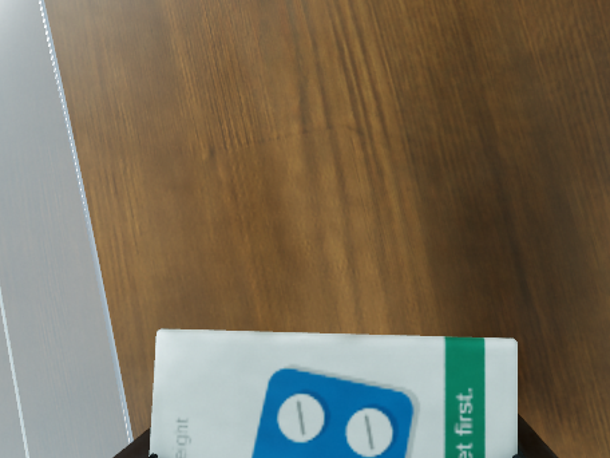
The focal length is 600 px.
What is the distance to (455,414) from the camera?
79 mm

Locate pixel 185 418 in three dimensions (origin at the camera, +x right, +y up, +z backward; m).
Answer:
(-0.016, -0.026, -0.081)

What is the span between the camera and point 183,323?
216mm

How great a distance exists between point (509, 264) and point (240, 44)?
12.8 centimetres

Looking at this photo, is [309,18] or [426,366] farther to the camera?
[309,18]

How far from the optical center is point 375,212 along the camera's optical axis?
21.2cm

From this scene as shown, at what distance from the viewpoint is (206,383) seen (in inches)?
3.22

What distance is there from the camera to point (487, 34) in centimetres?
21.5

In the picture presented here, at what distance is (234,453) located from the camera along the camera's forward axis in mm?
79

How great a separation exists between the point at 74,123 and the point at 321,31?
0.10m

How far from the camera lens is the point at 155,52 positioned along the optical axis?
23.2 centimetres

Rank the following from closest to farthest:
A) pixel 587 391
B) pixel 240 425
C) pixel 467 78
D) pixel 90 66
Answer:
pixel 240 425 → pixel 587 391 → pixel 467 78 → pixel 90 66

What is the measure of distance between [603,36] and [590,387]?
12.4cm

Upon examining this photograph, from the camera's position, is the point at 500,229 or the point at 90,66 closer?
the point at 500,229

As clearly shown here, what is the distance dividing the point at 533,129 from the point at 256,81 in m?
0.10

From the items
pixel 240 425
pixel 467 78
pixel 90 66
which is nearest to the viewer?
pixel 240 425

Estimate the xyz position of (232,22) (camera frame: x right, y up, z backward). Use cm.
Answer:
(-2.7, 7.8, -23.0)

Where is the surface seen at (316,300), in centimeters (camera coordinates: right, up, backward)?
(0.4, -2.5, -21.0)

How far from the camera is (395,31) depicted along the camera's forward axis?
0.22 metres

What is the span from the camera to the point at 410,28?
0.22m

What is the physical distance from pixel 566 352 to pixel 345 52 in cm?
13.2

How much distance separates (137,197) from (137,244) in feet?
0.06

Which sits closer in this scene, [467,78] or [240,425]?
[240,425]
